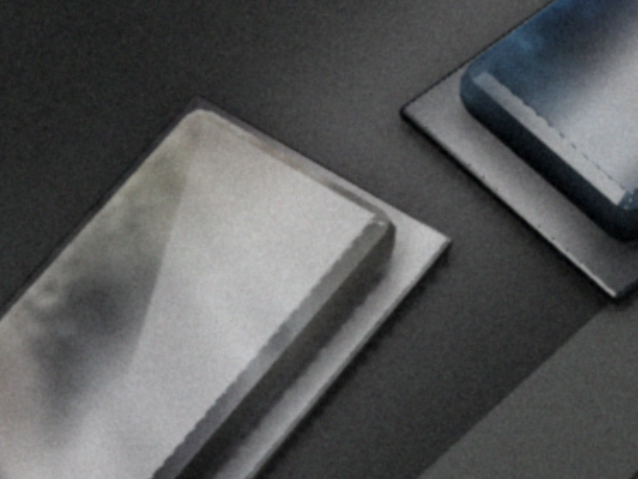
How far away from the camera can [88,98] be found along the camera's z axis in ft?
2.67

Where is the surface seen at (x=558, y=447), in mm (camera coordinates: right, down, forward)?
(43, 38, 768)

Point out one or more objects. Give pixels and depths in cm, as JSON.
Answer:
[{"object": "grey rectangular slab", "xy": [211, 373], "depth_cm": 75.7}]

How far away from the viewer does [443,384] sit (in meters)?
0.78

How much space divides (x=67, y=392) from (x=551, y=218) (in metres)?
0.10

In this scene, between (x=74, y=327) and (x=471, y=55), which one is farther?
(x=471, y=55)

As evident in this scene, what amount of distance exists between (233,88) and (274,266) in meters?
0.06

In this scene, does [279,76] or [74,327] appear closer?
[74,327]

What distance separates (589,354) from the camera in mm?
780

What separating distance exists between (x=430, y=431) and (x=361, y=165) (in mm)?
61

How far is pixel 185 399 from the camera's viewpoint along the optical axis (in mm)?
754

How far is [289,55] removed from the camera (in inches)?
32.27

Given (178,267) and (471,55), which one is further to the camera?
(471,55)

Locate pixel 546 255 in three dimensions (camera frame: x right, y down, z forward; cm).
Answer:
(4.3, 0.3, 79.3)

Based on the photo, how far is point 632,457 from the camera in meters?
0.77

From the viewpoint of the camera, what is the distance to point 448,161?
806mm

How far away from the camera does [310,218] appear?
2.551 ft

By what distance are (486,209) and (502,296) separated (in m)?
0.02
